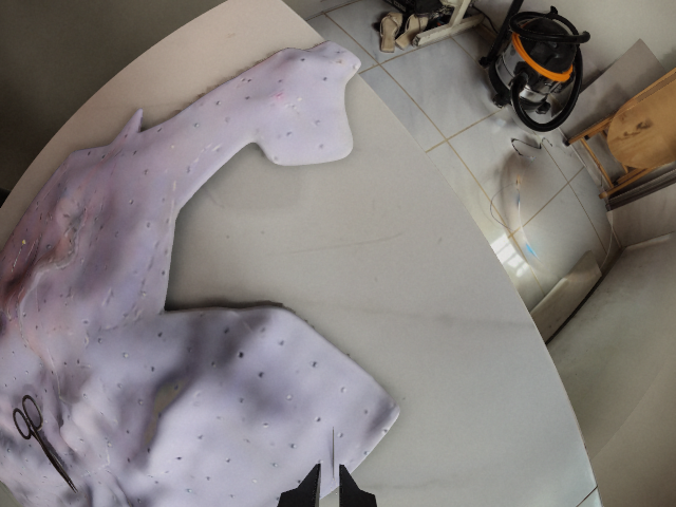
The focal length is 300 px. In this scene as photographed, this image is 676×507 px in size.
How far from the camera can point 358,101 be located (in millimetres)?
176

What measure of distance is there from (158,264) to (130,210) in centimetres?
3.7

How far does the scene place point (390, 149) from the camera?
0.566 ft

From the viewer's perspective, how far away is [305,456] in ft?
0.477

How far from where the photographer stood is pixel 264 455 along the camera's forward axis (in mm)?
144

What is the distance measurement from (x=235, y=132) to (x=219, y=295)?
0.097m

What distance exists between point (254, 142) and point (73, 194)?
136 millimetres

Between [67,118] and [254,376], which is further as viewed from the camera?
[67,118]

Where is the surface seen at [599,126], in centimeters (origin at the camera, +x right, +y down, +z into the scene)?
(108.6, -52.9, 84.6)

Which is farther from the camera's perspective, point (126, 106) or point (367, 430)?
point (126, 106)

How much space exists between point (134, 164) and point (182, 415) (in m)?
0.148

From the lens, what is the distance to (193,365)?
0.466 ft

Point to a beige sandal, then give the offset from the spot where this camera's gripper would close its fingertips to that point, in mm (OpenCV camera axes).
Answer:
(391, 21), offset (251, -1177, 981)

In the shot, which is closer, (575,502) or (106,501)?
(106,501)

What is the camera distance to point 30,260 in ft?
0.480

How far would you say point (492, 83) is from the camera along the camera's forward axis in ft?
3.502

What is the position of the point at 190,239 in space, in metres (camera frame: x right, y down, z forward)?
(-0.089, -0.009, 0.168)

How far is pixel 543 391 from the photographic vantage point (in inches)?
6.23
